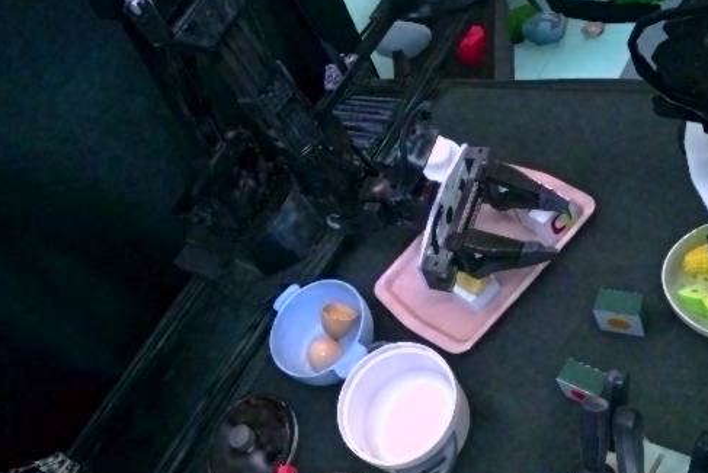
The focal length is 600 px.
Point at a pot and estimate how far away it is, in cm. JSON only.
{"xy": [375, 409], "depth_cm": 60.7}
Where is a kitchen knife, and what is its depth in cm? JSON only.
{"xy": [630, 415], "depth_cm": 32.6}
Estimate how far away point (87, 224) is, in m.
0.800
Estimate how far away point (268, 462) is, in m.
0.634
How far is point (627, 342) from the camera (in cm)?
52.0
